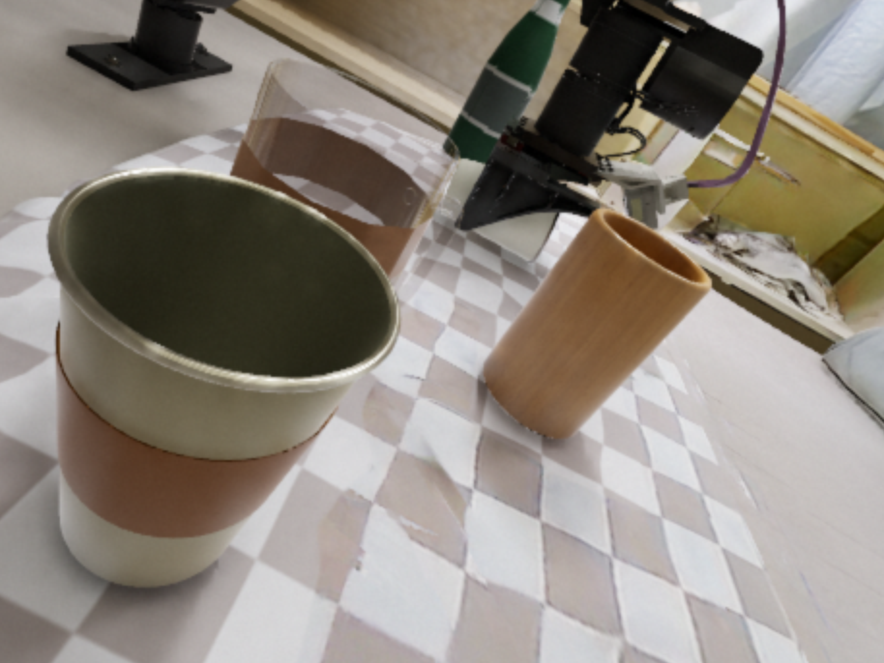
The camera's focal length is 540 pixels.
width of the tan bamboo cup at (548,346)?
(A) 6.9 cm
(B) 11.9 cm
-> (A) 6.9 cm
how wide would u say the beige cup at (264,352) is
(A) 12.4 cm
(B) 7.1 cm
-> (B) 7.1 cm
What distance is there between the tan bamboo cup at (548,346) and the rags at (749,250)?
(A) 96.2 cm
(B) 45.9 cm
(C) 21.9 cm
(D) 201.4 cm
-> (A) 96.2 cm
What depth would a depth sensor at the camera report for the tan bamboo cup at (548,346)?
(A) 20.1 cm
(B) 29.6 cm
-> (B) 29.6 cm
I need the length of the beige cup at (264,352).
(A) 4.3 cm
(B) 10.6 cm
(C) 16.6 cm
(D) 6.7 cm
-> (B) 10.6 cm
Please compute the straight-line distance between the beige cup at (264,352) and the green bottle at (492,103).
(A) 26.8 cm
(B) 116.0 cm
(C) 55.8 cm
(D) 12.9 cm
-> (C) 55.8 cm
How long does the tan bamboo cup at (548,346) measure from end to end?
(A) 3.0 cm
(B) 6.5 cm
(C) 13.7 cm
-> (C) 13.7 cm
